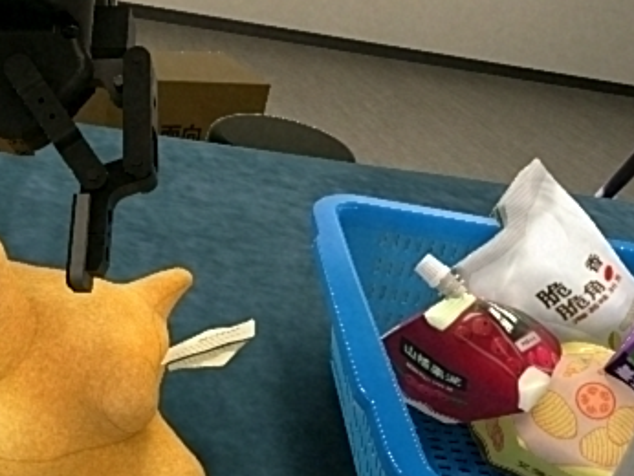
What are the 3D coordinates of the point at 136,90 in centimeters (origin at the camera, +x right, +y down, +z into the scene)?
(-7.7, -6.3, 32.7)

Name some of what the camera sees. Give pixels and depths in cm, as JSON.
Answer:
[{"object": "red pouch", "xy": [448, 378], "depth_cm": 44.6}]

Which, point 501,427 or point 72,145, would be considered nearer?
point 72,145

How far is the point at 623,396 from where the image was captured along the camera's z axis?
1.419 feet

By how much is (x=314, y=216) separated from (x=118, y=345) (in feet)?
0.52

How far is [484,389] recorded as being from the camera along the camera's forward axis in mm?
437

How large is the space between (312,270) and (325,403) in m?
0.16

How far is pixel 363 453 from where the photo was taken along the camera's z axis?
40.1 cm

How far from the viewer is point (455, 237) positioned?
511mm

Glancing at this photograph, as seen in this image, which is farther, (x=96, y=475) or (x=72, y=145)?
(x=96, y=475)

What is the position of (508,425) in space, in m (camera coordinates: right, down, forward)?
(0.100, 0.099, 0.447)

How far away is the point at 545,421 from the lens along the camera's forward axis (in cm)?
43.5

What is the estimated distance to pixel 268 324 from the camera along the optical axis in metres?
0.55

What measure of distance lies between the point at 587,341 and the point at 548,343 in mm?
36

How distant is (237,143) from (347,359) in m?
1.46

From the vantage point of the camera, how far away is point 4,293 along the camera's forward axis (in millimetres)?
309

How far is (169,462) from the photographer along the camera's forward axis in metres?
0.36

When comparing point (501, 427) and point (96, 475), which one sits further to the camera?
point (501, 427)
